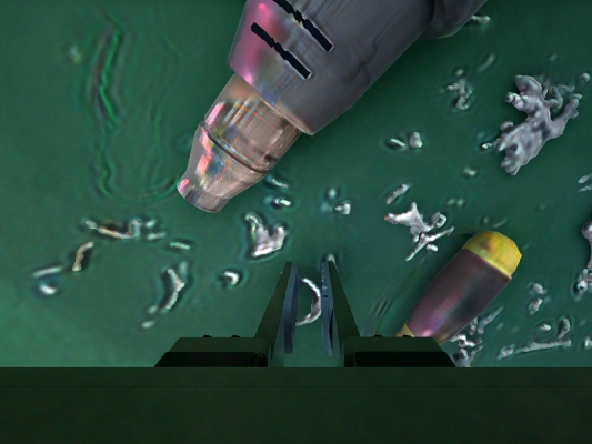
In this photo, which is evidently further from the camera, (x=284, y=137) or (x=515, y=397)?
(x=284, y=137)

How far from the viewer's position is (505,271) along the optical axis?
12.9cm

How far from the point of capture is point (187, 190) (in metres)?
0.13

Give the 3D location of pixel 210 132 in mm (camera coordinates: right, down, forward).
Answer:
(-34, -36, 112)

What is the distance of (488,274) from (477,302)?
0.01 m

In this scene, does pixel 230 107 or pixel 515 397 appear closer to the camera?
pixel 515 397

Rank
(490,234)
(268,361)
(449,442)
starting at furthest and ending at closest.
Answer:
(490,234) → (268,361) → (449,442)

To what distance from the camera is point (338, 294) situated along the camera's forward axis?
0.11 metres

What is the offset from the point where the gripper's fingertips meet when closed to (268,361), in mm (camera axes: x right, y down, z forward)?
(-15, 2, -83)

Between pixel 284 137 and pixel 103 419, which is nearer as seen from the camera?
pixel 103 419

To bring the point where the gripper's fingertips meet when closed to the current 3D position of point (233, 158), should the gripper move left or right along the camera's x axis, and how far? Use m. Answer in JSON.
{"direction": "left", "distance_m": 0.033}

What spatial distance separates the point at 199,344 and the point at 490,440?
2.53 inches

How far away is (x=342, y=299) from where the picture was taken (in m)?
0.11

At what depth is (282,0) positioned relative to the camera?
0.09 m

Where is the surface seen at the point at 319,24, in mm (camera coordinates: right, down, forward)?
(8, -61, 86)

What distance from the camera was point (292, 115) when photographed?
0.10 m

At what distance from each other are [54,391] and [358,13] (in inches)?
4.77

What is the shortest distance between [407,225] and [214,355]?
0.401 ft

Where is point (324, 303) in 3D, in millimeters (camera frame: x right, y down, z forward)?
(12, 33, 109)

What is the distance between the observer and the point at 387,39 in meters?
0.09

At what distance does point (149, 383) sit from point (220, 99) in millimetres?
97

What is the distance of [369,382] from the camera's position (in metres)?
0.06

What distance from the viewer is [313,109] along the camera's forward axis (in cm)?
10.3

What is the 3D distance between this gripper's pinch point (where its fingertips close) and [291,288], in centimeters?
3.4

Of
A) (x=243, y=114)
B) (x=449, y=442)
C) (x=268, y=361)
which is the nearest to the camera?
(x=449, y=442)

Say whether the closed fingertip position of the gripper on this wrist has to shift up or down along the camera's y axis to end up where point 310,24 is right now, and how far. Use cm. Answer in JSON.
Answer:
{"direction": "up", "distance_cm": 9.5}

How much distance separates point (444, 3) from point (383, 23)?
2.1 centimetres
